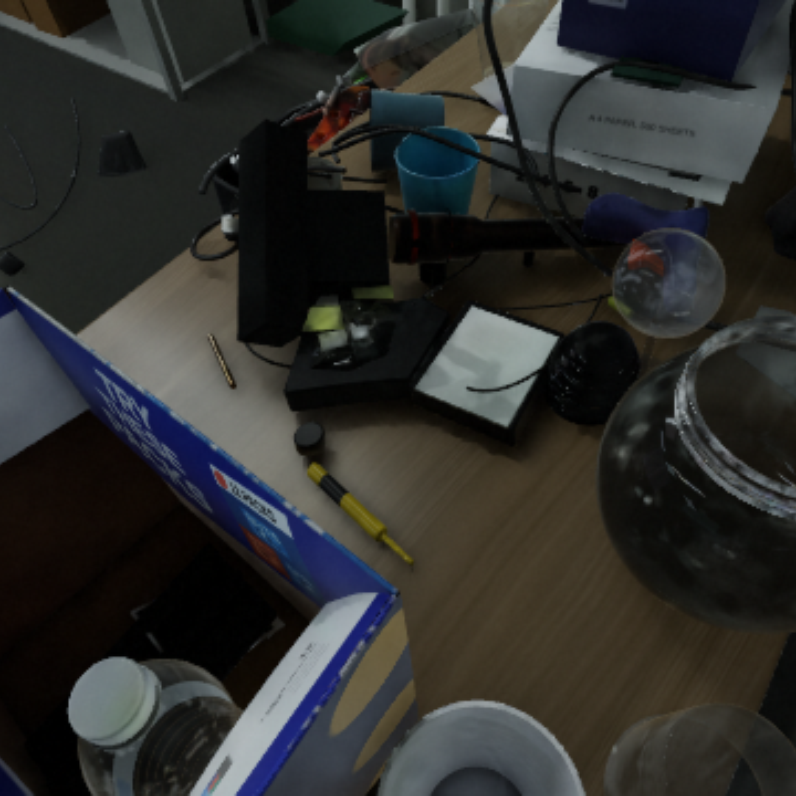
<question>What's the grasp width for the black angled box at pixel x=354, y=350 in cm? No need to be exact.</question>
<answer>11 cm</answer>
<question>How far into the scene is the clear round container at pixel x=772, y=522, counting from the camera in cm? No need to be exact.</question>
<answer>33 cm</answer>
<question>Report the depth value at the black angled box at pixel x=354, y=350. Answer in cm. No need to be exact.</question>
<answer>54 cm</answer>
